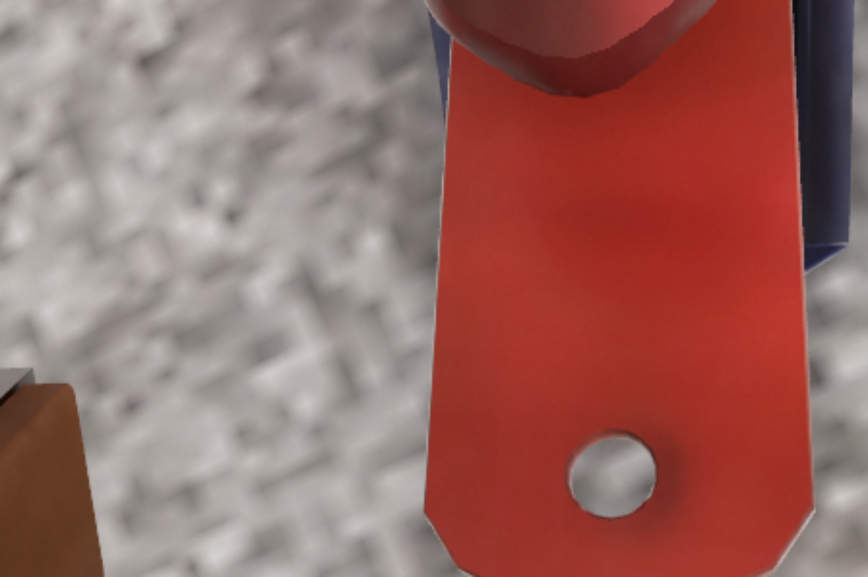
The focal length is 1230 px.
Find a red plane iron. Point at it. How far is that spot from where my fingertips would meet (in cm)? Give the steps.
Where the fingertips would meet: at (513, 467), depth ≈ 8.3 cm
Red plane iron: at (684, 270), depth ≈ 10.2 cm
Ahead = object depth - fingertip depth = 10.2 - 8.3 = 1.9 cm
Right of the fingertips ≈ 1.5 cm
Down from the fingertips ≈ -1.5 cm
Total distance = sqrt(ahead^2 + right^2 + down^2) = sqrt(1.9^2 + 1.5^2 + (-1.5)^2) = 2.8 cm
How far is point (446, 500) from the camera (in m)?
0.101
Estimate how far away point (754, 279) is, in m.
0.100
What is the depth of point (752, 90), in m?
0.106
